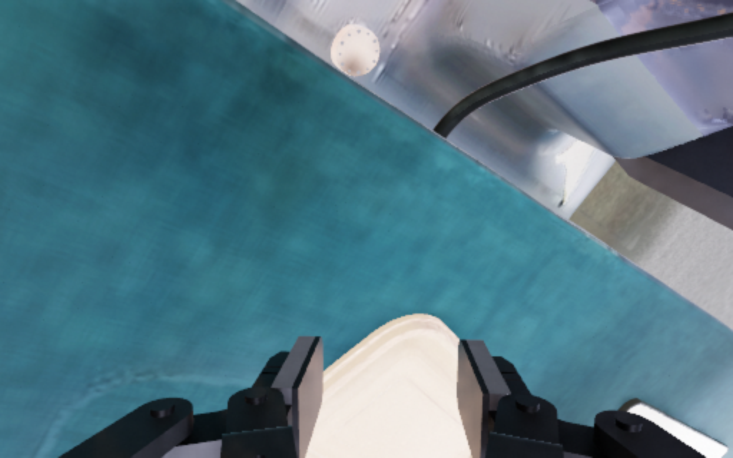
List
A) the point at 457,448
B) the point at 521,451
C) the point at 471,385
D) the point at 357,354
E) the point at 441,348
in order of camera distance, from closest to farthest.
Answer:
the point at 521,451
the point at 471,385
the point at 357,354
the point at 441,348
the point at 457,448

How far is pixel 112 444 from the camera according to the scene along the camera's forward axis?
0.301 feet

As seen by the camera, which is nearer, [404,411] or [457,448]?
[404,411]

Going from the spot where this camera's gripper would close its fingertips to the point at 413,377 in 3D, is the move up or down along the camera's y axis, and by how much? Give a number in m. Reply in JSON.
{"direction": "down", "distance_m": 0.041}

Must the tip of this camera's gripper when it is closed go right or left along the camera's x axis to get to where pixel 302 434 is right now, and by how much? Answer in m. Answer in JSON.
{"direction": "left", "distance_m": 0.023}

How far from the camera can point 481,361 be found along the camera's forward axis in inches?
5.17

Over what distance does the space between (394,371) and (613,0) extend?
340 mm

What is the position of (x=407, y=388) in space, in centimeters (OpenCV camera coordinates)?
(2.3, 9.1, 28.5)

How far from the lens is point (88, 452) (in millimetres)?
89

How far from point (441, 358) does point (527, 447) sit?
0.216m

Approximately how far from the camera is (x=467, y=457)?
13.94 inches

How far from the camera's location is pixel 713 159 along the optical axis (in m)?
0.583

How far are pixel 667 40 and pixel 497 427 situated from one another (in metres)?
0.340

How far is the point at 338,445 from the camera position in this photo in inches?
11.39

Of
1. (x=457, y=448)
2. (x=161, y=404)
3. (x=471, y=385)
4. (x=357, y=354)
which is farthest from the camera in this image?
(x=457, y=448)

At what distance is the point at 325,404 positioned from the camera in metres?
0.273

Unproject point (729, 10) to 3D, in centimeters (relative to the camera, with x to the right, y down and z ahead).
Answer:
(24.8, -14.9, 33.9)

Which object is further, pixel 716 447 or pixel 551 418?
pixel 716 447

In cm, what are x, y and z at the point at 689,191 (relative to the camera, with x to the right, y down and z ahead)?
(41.8, -4.9, 64.4)

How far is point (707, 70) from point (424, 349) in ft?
1.124

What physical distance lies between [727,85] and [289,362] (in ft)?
1.481

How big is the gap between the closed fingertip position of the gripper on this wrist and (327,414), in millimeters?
140

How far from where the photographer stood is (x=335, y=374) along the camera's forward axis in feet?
0.856

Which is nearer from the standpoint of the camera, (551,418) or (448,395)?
(551,418)

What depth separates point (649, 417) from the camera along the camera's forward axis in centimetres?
44.8

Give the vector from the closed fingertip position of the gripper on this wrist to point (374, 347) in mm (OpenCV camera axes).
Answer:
(-3, 18, 112)

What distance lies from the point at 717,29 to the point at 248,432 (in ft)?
1.222
